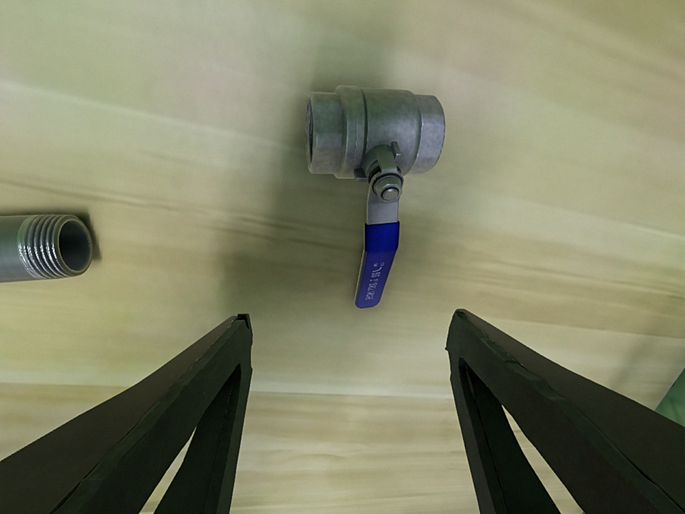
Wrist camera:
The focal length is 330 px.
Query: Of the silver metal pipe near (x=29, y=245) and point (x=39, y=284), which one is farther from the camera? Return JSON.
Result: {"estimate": "point (x=39, y=284)"}
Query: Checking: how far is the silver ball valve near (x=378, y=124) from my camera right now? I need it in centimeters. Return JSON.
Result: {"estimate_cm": 14.5}
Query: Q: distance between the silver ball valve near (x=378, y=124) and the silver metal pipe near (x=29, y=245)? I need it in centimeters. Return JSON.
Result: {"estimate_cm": 16.5}
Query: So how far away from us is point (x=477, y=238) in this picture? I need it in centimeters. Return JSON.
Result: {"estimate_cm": 22.7}
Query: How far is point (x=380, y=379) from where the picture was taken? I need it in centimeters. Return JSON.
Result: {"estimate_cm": 25.9}
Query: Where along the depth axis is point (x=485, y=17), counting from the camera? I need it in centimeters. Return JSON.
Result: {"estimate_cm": 17.6}
